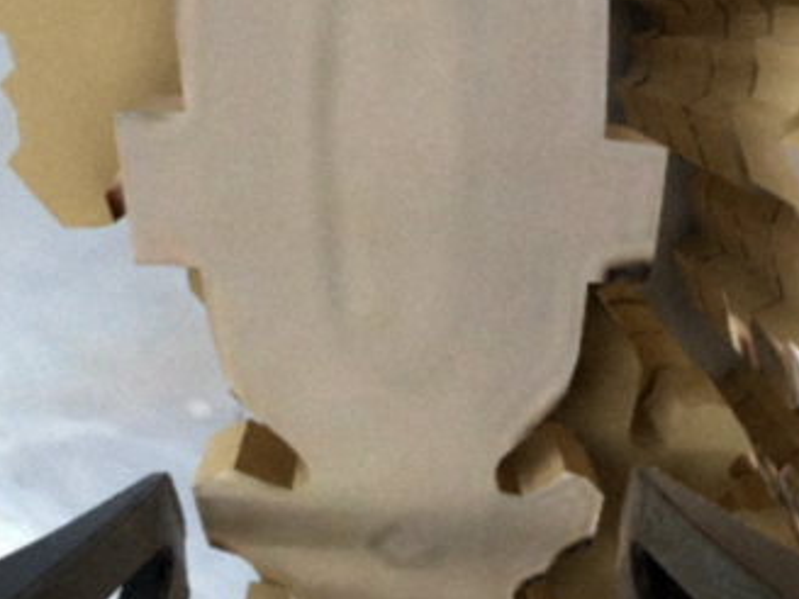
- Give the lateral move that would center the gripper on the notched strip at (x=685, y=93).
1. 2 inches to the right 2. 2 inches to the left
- 1
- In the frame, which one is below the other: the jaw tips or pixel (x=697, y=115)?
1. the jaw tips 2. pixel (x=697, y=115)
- 1
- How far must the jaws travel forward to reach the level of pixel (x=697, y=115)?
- 1 inch
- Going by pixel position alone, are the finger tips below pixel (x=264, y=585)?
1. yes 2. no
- 2
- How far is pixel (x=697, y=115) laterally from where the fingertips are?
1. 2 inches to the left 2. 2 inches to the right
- 2
